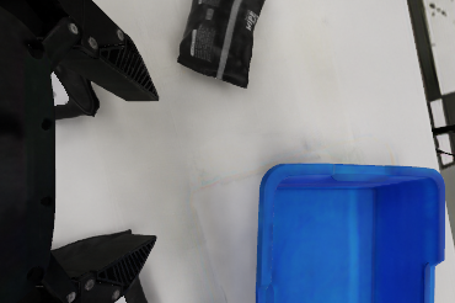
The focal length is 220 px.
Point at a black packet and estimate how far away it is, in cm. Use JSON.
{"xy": [212, 35], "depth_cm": 23.7}
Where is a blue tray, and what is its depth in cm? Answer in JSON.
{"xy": [362, 274], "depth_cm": 33.4}
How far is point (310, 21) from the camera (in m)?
0.307
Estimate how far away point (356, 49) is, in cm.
32.7
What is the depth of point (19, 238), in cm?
6.2
